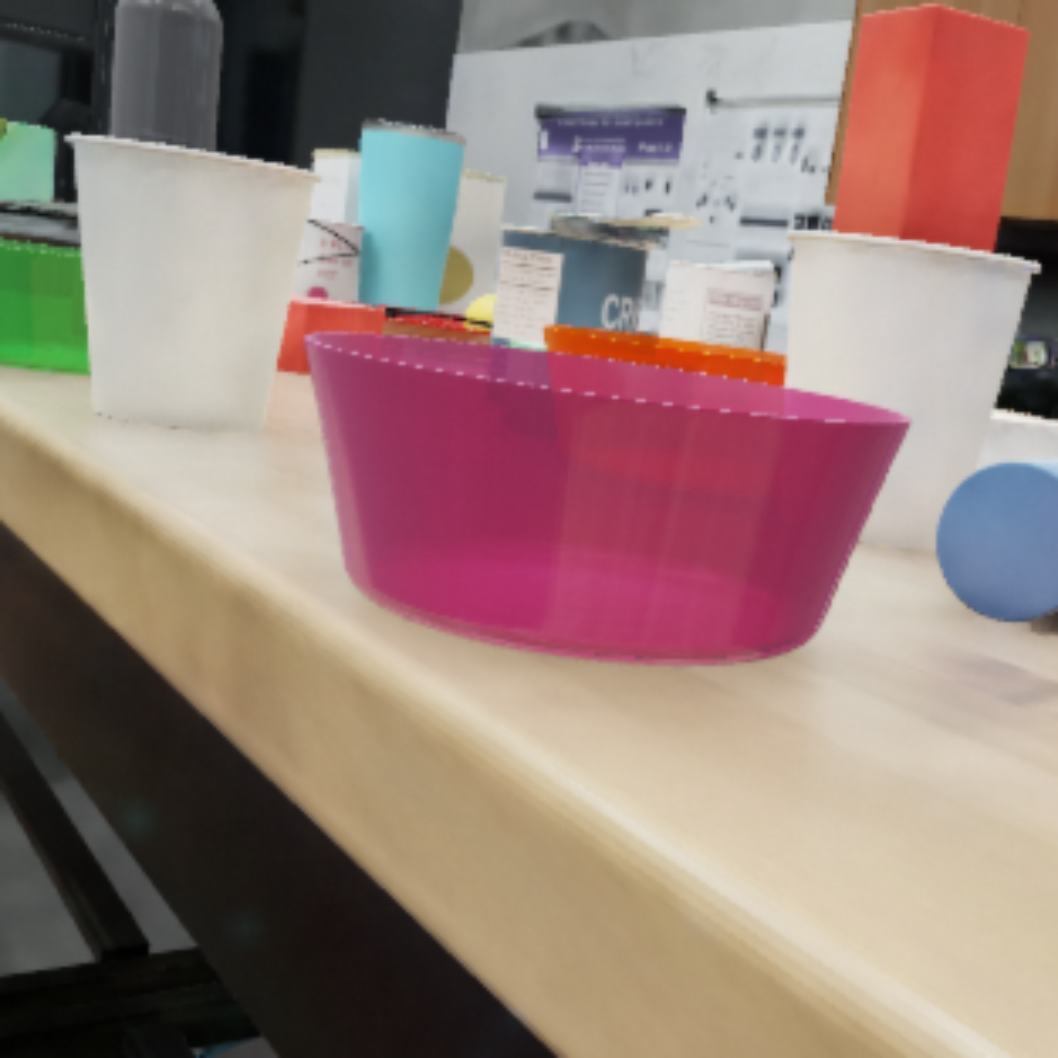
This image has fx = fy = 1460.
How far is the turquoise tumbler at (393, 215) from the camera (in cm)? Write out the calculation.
True size ≈ 8.0 cm
Opposite edges: (358, 211), (452, 222)
Size in pixels = √((452 - 358)² + (222 - 211)²) = 95 px
Depth = focal length · true size / size in pixels = 1460 · 8.0 / 95 = 122.9 cm
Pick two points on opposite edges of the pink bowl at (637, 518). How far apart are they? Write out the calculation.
True size ≈ 9.7 cm
Opposite edges: (328, 471), (854, 547)
Size in pixels = √((854 - 328)² + (547 - 471)²) = 531 px
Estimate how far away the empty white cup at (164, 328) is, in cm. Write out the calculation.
True size ≈ 9.1 cm
Opposite edges: (148, 425), (194, 149)
Size in pixels = √((194 - 148)² + (425 - 149)²) = 280 px
Depth = focal length · true size / size in pixels = 1460 · 9.1 / 280 = 47.5 cm
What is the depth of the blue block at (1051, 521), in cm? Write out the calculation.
True size ≈ 3.6 cm
Opposite edges: (1048, 460), (1057, 611)
Size in pixels = √((1057 - 1048)² + (611 - 460)²) = 151 px
Depth = focal length · true size / size in pixels = 1460 · 3.6 / 151 = 34.8 cm
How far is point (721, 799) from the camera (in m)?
0.199
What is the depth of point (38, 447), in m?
0.441
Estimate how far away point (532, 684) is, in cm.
24.3
